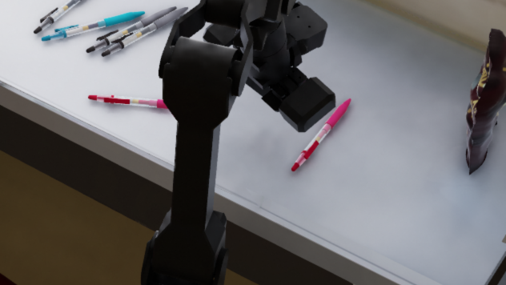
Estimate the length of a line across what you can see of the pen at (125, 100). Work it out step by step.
True size ≈ 9.0 cm
Edges: (88, 96), (156, 104)
Apparent size = √((156 - 88)² + (104 - 96)²) = 68 px
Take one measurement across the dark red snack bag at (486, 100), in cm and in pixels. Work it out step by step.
True size ≈ 18.0 cm
Edges: (474, 170), (500, 29)
Apparent size = √((500 - 474)² + (170 - 29)²) = 143 px
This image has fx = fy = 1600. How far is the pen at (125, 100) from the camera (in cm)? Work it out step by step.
Distance from the camera = focal length · true size / apparent size = 1600 · 9.0 / 68 = 211.8 cm
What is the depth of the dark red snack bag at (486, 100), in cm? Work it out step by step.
Distance from the camera = focal length · true size / apparent size = 1600 · 18.0 / 143 = 201.4 cm
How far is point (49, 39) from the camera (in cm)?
213.4
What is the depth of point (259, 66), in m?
1.90
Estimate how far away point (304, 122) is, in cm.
191.0
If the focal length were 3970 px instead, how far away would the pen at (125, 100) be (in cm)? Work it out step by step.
Distance from the camera = focal length · true size / apparent size = 3970 · 9.0 / 68 = 525.4 cm
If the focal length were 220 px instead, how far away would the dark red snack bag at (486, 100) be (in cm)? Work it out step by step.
Distance from the camera = focal length · true size / apparent size = 220 · 18.0 / 143 = 27.7 cm
